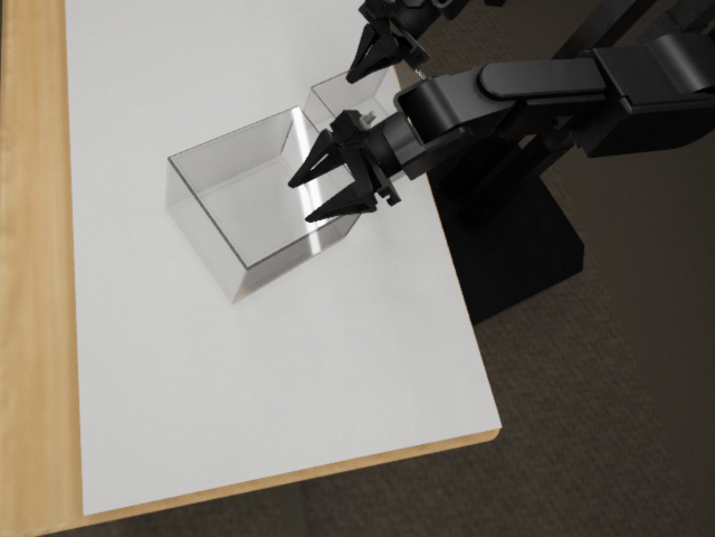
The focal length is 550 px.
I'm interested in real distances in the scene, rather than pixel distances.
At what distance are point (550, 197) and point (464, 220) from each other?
1.086 feet

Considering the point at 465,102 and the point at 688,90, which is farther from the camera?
the point at 688,90

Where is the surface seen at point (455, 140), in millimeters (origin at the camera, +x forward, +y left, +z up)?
(567, -100, 131)

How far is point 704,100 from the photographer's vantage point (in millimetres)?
630

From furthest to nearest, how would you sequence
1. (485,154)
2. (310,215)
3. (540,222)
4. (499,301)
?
1. (540,222)
2. (499,301)
3. (485,154)
4. (310,215)

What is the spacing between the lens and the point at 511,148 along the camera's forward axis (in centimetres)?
133.9

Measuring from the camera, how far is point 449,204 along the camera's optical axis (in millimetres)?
1486

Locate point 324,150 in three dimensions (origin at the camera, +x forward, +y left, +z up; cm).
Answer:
(59.2, 3.6, 12.8)

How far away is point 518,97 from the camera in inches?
22.80

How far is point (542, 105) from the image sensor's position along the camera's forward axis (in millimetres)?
593

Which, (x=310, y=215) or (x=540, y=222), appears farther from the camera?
(x=540, y=222)

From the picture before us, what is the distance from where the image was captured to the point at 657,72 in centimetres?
63.2

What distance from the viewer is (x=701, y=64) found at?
64.7 centimetres

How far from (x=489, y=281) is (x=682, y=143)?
0.759 metres

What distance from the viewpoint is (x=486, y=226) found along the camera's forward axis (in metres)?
1.498

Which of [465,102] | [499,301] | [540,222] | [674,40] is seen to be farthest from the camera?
[540,222]

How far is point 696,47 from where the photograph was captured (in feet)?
2.174

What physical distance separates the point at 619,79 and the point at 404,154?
255 millimetres

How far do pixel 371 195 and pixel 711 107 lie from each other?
0.399m

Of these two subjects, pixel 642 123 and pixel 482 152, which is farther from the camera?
pixel 482 152

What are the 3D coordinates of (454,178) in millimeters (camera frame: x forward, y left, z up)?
(1440, -251, 234)

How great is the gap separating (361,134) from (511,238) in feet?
3.540

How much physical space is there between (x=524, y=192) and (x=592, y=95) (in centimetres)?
100.7
